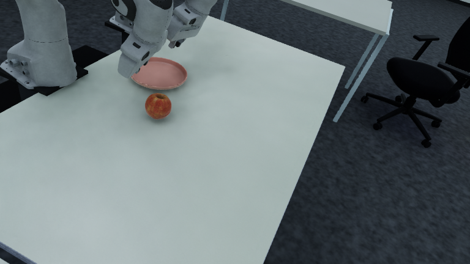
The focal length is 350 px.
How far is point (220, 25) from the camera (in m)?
1.668
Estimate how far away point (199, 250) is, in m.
0.734
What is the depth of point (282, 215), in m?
0.851
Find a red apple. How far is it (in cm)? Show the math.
Pixel: (156, 106)
Edges: (158, 92), (158, 119)
Apparent span = 119 - 92 = 27 px
Physical span ~ 7.8 cm
Depth = focal length * physical span / apparent span = 350 * 7.8 / 27 = 101.1 cm
